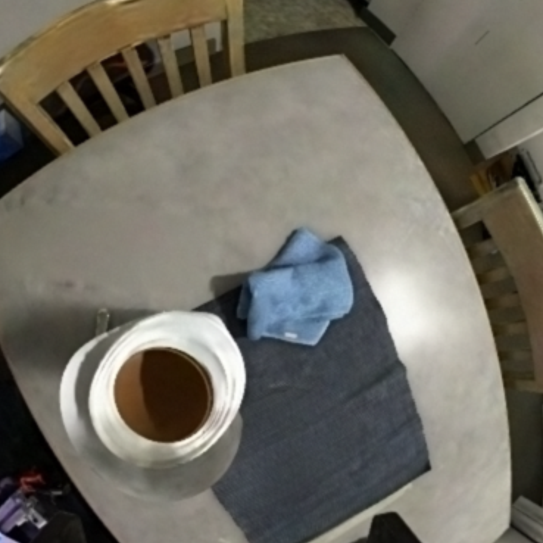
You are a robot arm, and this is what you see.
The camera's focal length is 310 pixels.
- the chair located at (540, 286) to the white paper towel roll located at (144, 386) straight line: 24 in
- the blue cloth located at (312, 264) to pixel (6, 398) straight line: 21 in
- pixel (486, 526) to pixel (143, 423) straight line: 34 in
